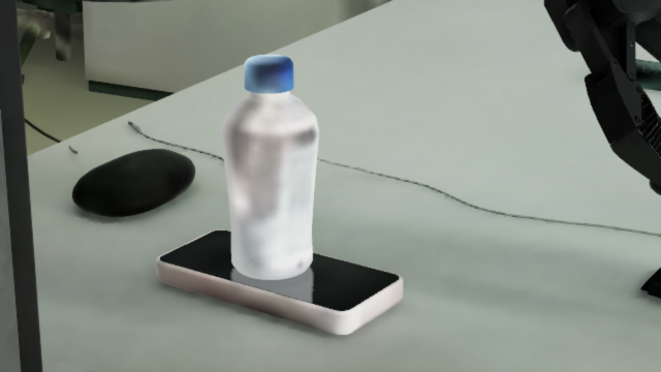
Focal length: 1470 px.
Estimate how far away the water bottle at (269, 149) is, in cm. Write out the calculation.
Real span ≈ 15.0 cm
Endpoints: (269, 55), (269, 280)
Span in the image = 280 − 55 = 225 px
Distance = focal length × real span / span in the image = 1470 × 15.0 / 225 = 98.0 cm
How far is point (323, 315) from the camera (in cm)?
94.7
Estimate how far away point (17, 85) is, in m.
0.544
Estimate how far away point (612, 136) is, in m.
0.970
